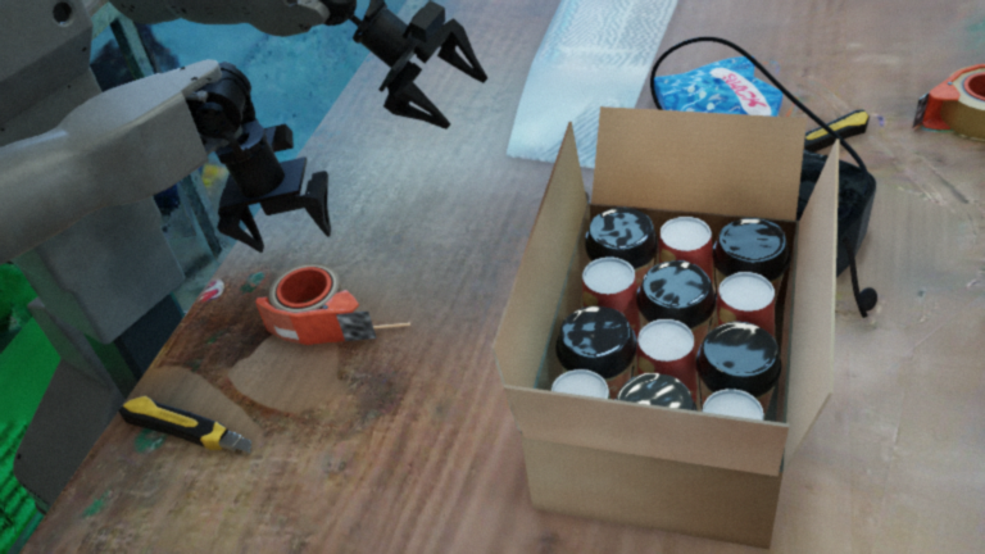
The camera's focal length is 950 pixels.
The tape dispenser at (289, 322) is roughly 12.8 centimeters across.
